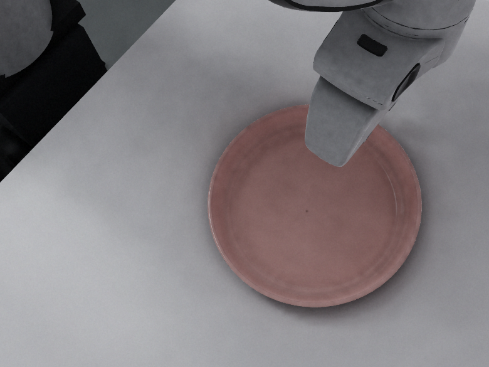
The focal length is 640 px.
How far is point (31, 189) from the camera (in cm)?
62.0
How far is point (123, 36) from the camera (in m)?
1.593
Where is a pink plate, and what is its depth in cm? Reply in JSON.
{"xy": [364, 216], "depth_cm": 60.0}
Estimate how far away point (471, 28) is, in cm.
69.4
